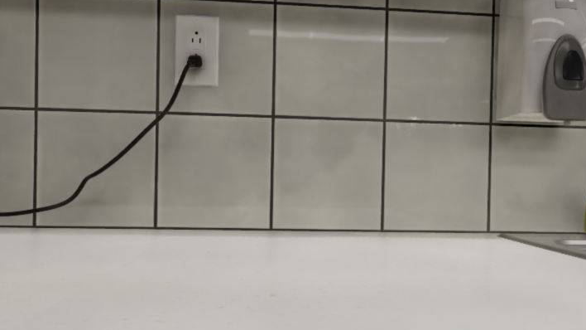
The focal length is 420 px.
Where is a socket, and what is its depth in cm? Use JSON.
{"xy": [210, 35], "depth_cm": 73.0}
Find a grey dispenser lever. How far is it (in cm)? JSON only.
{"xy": [562, 79], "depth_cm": 67.6}
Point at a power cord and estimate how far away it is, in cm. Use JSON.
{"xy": [29, 211], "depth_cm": 64.6}
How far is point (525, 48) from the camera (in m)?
0.699
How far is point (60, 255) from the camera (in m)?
0.476
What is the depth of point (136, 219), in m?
0.729
